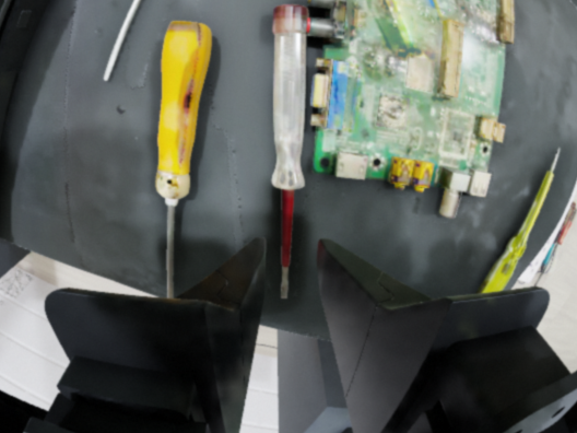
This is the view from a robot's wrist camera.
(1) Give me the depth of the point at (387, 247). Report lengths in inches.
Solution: It's roughly 6.3 inches from the lens.
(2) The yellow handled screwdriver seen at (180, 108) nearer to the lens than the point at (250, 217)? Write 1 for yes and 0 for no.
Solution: 1
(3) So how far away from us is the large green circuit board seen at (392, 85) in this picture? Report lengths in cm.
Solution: About 12.4 centimeters from the camera.
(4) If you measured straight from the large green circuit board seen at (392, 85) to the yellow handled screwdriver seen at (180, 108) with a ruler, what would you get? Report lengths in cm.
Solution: I get 9.5 centimeters.
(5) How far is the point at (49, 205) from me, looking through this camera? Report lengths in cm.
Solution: The depth is 13.9 centimeters.
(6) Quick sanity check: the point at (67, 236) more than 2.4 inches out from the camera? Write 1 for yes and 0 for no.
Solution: 1
